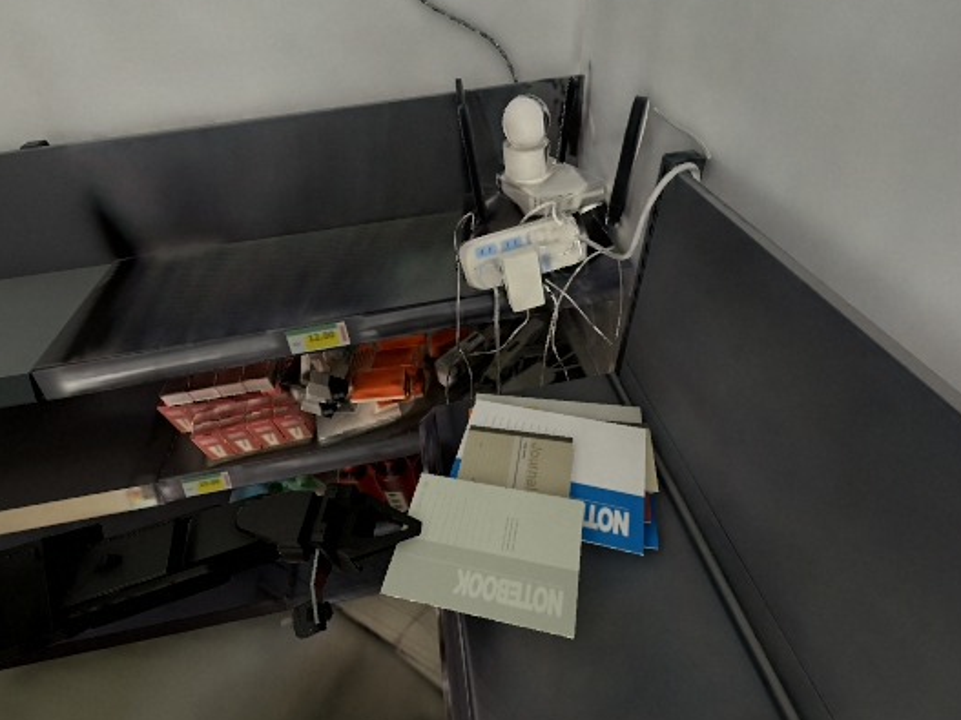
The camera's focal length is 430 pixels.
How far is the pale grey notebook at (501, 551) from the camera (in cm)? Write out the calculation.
Physical size ≈ 17.5 cm
Edge pixels: (421, 533), (579, 570)
Apparent size = √((579 - 421)² + (570 - 533)²) = 162 px
Depth = focal length · physical size / apparent size = 430 · 17.5 / 162 = 46.5 cm
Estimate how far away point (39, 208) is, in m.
0.72
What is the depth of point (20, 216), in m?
0.73
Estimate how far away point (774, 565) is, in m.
0.42
